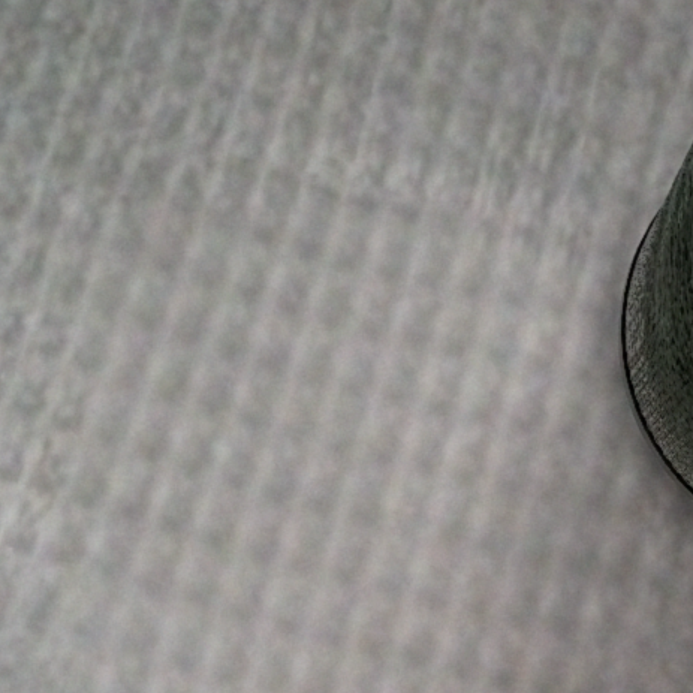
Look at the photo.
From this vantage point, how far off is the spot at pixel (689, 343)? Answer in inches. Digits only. 4.6
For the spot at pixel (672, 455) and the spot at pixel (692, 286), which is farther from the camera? spot at pixel (672, 455)
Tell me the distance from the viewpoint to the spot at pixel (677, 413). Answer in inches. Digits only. 5.3
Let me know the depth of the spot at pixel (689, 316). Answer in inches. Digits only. 4.5
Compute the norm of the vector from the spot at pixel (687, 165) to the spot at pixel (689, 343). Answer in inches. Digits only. 0.9
